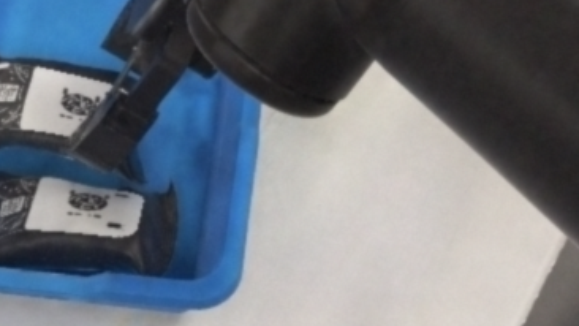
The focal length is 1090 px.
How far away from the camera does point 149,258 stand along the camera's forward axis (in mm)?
614

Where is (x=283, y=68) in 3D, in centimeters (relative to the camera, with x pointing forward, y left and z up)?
(41.8, 0.2, 3.6)

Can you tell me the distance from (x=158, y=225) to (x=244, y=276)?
66 millimetres

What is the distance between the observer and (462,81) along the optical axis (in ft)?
1.230

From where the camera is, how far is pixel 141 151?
70.6cm

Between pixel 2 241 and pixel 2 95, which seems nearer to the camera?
pixel 2 241

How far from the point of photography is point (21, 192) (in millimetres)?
637

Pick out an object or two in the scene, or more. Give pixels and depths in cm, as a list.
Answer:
- black packet (102, 228): 61.0 cm

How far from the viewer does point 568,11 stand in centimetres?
36.3

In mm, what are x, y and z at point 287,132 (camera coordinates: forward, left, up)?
(732, 2, 21)

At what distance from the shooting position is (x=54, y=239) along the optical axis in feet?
1.990

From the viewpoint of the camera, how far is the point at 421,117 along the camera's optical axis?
0.753 meters

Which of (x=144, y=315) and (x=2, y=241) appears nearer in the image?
(x=2, y=241)

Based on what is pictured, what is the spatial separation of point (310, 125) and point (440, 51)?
1.188 feet

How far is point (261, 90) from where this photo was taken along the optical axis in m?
0.419

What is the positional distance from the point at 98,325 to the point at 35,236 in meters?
0.073

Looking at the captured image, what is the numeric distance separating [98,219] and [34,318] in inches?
3.06

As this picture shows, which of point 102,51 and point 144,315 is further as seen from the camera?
point 102,51
